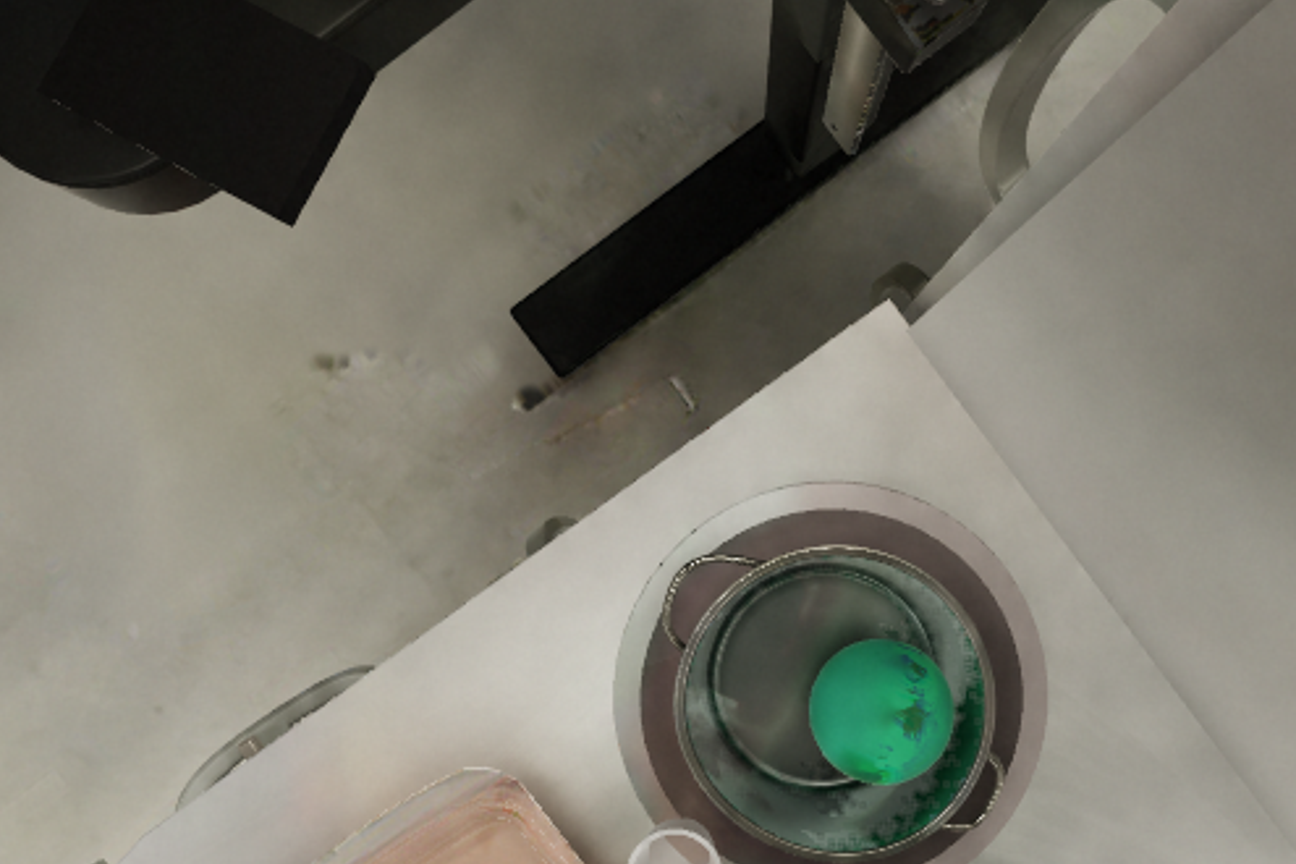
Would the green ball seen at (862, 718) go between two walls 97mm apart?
Yes
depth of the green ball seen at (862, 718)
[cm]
Depth: 37.7cm.
